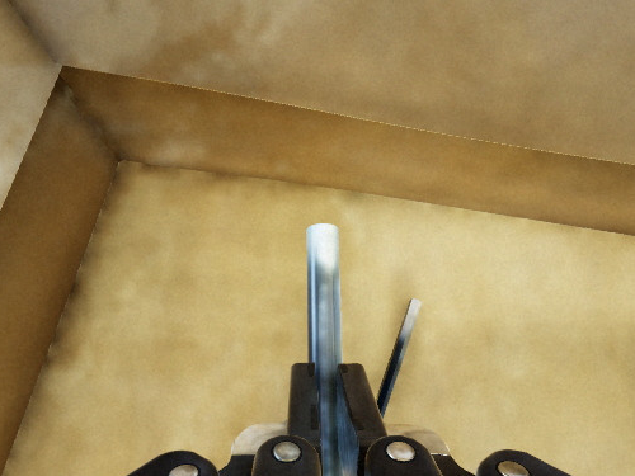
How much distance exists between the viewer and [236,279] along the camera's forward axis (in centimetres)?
22.1

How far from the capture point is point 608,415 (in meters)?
0.212

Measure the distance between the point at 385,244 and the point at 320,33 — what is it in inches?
4.73

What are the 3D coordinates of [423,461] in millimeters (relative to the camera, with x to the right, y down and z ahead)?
(19, 40, 88)

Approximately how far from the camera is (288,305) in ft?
0.718

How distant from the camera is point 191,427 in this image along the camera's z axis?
19.9cm

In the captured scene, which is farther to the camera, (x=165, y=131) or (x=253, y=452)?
(x=165, y=131)

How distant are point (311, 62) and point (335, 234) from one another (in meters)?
0.052

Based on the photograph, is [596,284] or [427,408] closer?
[427,408]

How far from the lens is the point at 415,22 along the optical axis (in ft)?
0.409

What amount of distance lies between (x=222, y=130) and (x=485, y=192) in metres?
0.120

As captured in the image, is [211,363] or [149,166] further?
[149,166]

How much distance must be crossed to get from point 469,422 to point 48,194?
194mm

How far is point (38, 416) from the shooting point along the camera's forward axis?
0.196 m

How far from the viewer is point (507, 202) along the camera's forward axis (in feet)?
0.753

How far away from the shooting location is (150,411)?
199 mm

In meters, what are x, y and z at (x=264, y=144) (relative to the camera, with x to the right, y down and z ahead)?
(-0.023, -0.041, 0.208)
